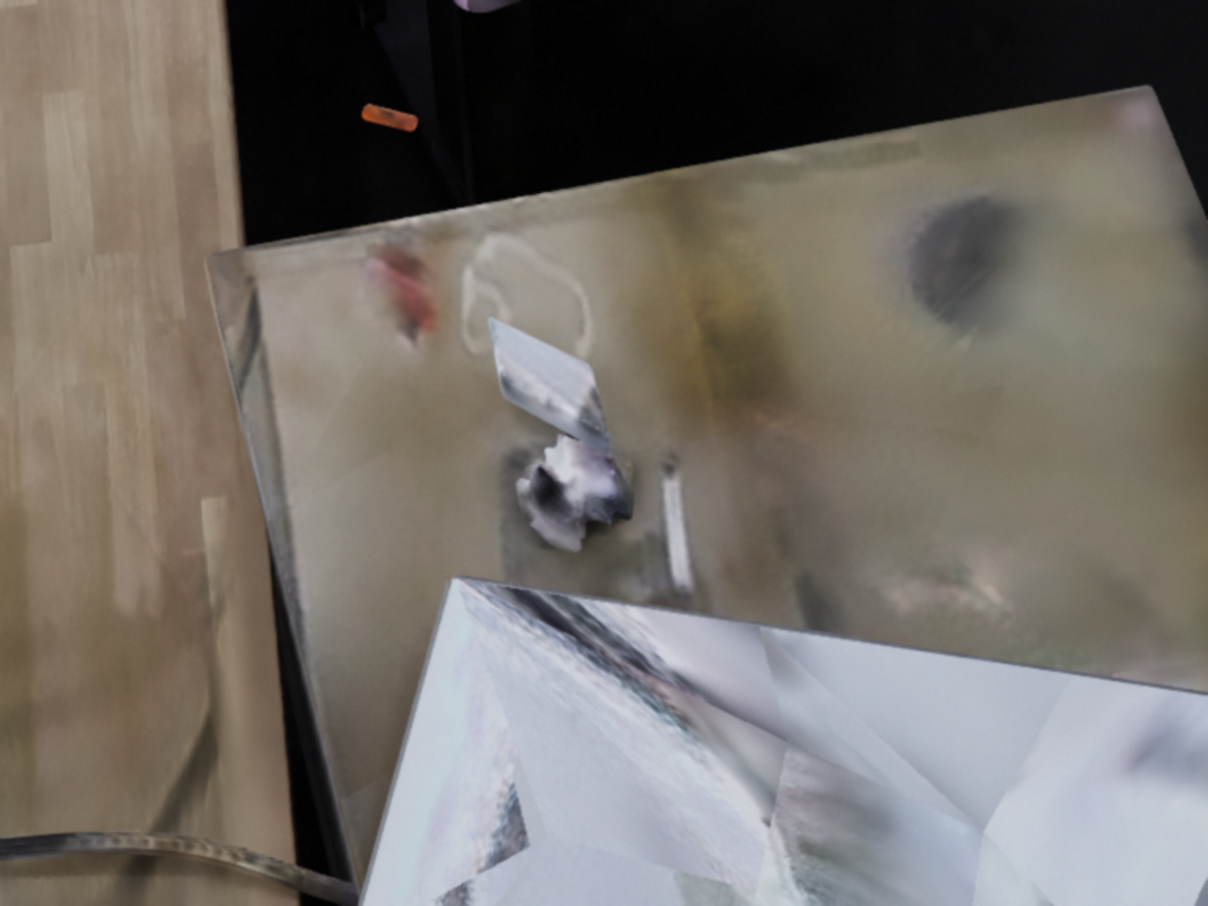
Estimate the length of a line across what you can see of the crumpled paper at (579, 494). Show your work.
Real size ~ 5.3 cm
Opposite edges: (545, 463), (611, 522)
Size in the image = sqrt((611 - 545)**2 + (522 - 463)**2) = 89 px
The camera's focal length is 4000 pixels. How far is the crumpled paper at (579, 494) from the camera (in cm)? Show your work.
Distance from the camera = focal length * real size / size in the image = 4000 * 5.3 / 89 = 238.2 cm
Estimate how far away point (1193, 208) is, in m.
2.457
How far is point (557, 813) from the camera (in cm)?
204.9
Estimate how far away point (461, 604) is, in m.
2.125
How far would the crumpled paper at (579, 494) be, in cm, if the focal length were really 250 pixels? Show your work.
Distance from the camera = focal length * real size / size in the image = 250 * 5.3 / 89 = 14.9 cm
